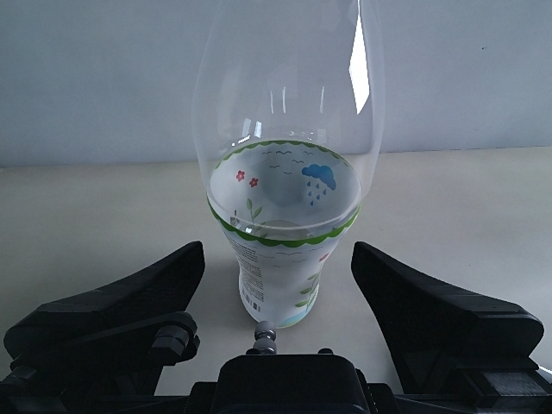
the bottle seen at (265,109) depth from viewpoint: 3.9 centimeters.
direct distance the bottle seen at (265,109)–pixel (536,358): 28.5 centimeters.
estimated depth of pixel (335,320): 17.0 centimeters.
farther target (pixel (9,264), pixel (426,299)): Pixel (9,264).
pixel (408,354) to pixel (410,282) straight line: 2.8 centimeters.
